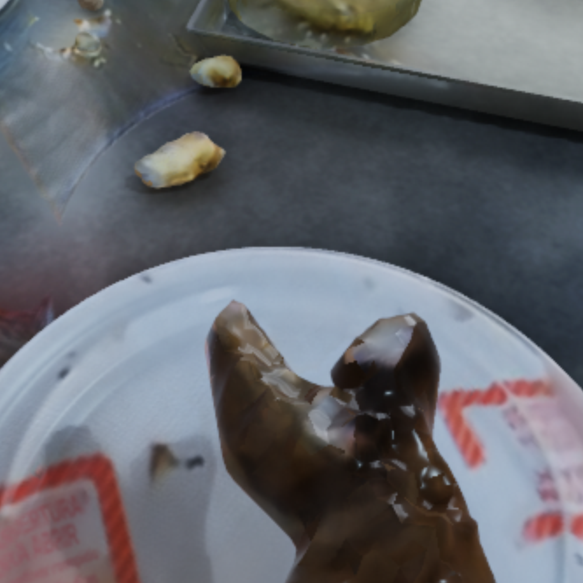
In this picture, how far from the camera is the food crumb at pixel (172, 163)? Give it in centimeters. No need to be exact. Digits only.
21
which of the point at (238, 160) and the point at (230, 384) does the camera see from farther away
point at (238, 160)
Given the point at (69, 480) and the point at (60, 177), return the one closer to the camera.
point at (69, 480)
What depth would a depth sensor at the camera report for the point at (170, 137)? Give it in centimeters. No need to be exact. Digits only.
23
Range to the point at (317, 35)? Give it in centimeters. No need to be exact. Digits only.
26
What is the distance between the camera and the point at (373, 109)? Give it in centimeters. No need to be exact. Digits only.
25
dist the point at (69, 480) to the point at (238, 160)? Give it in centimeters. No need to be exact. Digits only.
12
